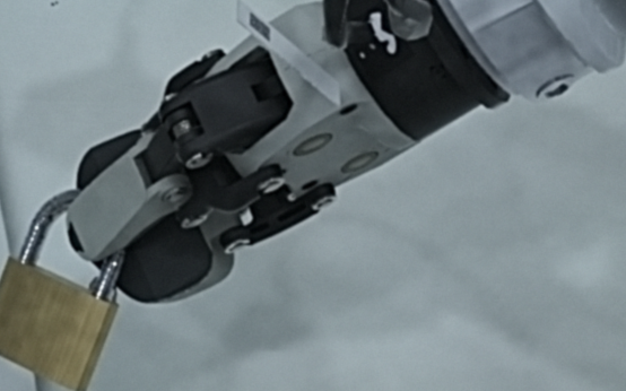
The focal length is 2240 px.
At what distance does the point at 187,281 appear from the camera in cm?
74.8

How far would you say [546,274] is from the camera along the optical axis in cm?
91.2

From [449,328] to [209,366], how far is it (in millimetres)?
97

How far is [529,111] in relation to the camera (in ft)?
3.135

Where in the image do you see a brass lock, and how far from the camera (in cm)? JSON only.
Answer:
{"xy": [62, 318], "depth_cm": 75.2}

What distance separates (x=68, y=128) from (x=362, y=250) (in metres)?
0.134

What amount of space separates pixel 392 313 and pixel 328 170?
17.1 centimetres

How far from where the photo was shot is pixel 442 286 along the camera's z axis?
2.967ft

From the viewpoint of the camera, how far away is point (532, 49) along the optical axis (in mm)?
680

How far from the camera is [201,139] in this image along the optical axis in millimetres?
696

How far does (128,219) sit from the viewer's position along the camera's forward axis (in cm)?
72.7

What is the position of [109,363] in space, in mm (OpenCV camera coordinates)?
(-79, 65, 873)

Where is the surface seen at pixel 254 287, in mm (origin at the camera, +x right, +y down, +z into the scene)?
(-23, 37, 897)

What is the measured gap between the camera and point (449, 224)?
3.021ft
